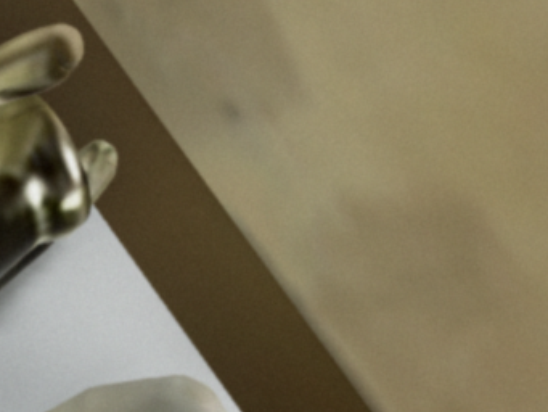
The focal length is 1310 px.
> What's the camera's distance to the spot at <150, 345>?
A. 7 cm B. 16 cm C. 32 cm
C
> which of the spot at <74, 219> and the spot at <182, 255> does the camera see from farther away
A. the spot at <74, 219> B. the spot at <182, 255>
B
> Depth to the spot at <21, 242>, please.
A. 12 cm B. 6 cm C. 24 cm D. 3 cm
C
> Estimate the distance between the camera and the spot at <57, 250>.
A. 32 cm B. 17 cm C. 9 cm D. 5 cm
A
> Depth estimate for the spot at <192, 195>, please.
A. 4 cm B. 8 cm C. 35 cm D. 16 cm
C
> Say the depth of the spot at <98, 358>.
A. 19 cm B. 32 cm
B
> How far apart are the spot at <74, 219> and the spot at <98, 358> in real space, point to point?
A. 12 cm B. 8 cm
B
